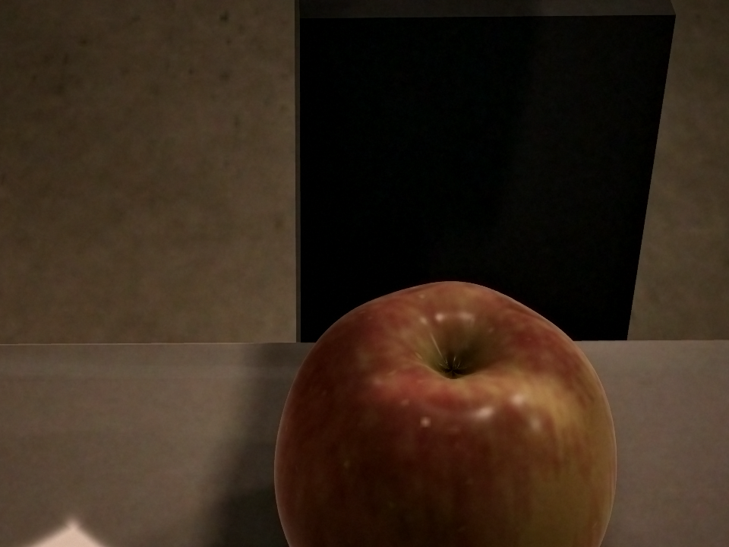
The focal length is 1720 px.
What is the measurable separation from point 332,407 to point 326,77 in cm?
29.9

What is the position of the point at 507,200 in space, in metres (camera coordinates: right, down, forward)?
(0.057, -0.029, 0.693)

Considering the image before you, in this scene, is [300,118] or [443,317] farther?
[300,118]

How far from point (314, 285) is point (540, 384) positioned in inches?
13.77

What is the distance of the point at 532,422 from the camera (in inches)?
14.39

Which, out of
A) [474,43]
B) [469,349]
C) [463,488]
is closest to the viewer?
[463,488]

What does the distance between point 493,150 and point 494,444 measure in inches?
12.91

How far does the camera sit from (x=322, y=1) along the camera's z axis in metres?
0.65

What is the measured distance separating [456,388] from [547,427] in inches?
0.83

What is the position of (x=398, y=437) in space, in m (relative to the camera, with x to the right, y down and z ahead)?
(0.007, 0.034, 0.363)

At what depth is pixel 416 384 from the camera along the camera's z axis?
36.7 cm

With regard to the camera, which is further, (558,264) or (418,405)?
(558,264)

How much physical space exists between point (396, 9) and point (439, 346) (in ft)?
0.93

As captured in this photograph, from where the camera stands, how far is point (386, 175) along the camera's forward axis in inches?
26.90

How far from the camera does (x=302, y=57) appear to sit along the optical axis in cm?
64.8

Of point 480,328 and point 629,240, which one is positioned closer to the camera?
point 480,328

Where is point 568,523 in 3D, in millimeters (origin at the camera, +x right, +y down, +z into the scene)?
(44, 54, 374)

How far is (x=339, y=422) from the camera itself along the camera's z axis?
0.37 meters

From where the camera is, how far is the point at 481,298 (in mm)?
390

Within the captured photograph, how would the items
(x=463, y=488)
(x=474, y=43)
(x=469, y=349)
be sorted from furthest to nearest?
1. (x=474, y=43)
2. (x=469, y=349)
3. (x=463, y=488)

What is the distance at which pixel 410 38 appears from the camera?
64.5 centimetres

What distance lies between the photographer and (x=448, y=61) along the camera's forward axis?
65.2 cm

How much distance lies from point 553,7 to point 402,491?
1.065 ft
